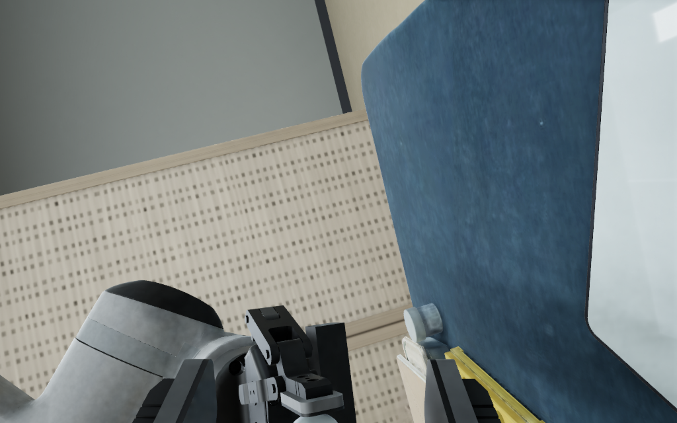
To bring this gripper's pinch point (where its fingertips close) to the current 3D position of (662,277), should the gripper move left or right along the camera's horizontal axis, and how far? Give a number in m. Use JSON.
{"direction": "right", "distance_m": 0.207}

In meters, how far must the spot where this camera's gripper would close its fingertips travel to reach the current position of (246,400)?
0.197

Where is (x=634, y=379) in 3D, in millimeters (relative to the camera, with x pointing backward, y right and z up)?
(-390, 220, -125)

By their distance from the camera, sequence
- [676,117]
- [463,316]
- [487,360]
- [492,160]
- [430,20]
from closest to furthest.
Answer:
[676,117]
[492,160]
[430,20]
[487,360]
[463,316]

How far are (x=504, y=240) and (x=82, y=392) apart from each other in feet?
1.341

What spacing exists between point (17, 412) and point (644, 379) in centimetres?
47.5

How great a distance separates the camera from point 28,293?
3.741 ft

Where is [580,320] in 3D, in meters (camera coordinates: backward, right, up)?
(-0.440, 0.203, -0.091)

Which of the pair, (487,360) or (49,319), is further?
(49,319)

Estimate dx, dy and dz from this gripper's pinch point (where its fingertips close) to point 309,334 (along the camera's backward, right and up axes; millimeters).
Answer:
(-279, -19, -50)

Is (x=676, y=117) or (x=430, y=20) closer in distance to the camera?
(x=676, y=117)

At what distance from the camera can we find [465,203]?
61.5 cm

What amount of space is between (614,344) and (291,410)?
26.5cm

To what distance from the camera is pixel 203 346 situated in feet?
1.477

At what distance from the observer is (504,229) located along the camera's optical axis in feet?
1.747

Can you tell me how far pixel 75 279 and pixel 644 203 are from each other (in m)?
1.142

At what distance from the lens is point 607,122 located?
1.112 ft

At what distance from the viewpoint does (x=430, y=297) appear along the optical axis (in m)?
0.859

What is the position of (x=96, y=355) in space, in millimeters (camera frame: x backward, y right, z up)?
(-422, -195, -116)

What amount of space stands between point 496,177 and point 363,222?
2.411 ft

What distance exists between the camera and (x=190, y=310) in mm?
461

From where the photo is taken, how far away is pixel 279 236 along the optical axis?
4.002ft

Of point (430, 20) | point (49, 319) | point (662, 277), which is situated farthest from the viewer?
point (49, 319)

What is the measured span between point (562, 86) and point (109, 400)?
420 millimetres

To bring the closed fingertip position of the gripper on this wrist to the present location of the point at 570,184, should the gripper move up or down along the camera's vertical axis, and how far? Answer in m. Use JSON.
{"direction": "up", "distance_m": 0.071}

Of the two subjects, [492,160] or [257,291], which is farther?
[257,291]

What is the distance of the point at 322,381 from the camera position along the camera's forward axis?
26.1 cm
